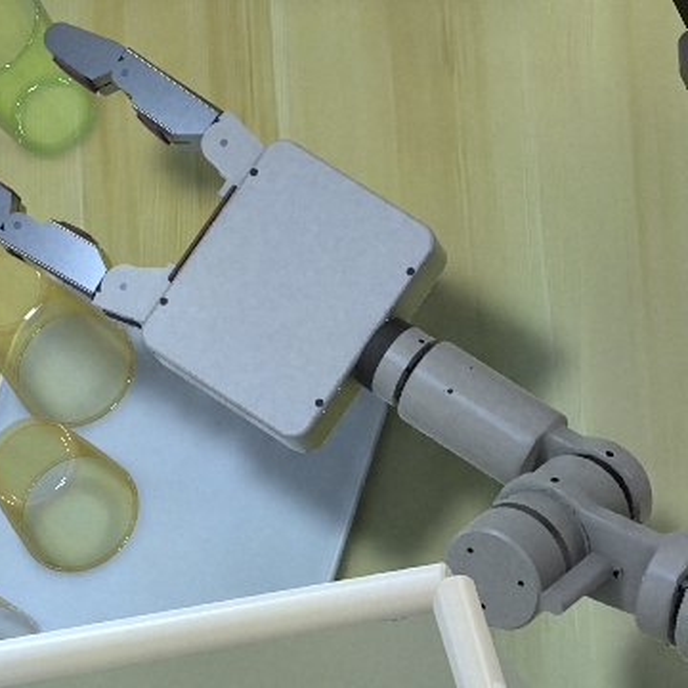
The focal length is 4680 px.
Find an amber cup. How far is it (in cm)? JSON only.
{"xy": [27, 471], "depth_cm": 293.3}
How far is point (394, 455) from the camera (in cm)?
295.5
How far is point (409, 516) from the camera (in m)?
2.934
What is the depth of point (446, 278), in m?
2.993
